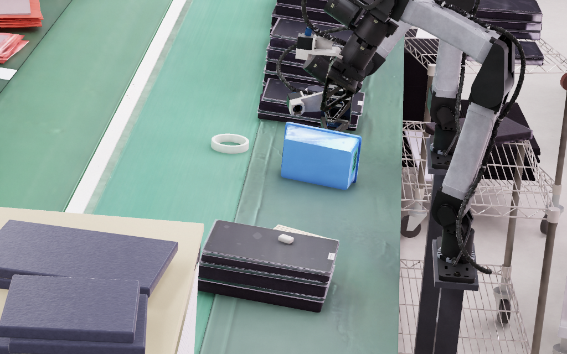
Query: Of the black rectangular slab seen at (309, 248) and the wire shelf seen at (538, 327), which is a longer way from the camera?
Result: the wire shelf
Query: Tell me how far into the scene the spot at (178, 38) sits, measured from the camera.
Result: 474 centimeters
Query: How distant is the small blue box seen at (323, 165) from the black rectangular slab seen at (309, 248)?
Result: 55 centimeters
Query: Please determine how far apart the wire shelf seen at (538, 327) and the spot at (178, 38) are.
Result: 128 centimeters
